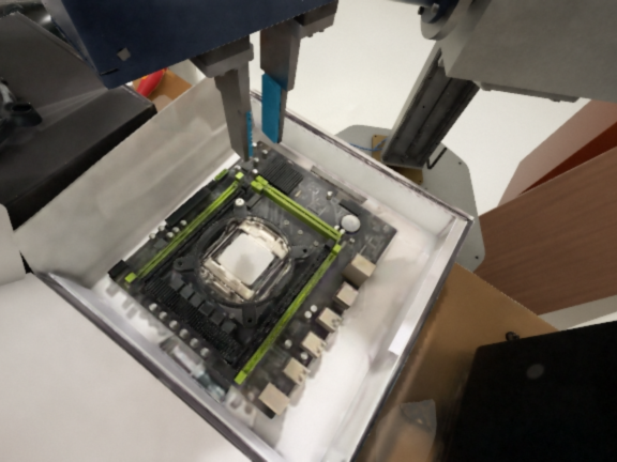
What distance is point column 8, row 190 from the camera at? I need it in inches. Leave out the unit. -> 7.9
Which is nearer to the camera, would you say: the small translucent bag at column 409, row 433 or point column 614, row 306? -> small translucent bag at column 409, row 433
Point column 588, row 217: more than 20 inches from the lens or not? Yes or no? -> yes
